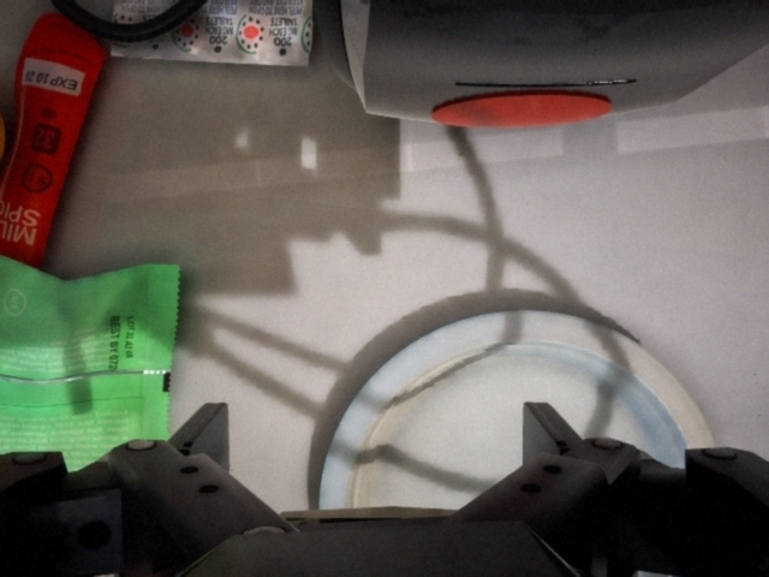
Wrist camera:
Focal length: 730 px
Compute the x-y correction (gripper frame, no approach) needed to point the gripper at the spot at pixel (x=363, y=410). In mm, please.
left by 6 mm and down by 16 mm
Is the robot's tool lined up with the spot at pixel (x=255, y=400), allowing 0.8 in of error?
no
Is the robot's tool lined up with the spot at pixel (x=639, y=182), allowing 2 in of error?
no
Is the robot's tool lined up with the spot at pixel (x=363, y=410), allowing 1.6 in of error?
yes
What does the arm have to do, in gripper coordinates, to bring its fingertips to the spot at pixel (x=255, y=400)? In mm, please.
left by 48 mm, down by 16 mm and forward by 93 mm
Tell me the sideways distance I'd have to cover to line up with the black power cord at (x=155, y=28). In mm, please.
left by 79 mm
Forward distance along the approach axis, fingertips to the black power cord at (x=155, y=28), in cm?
8.1 cm
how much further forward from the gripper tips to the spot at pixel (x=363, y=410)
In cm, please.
7.7 cm
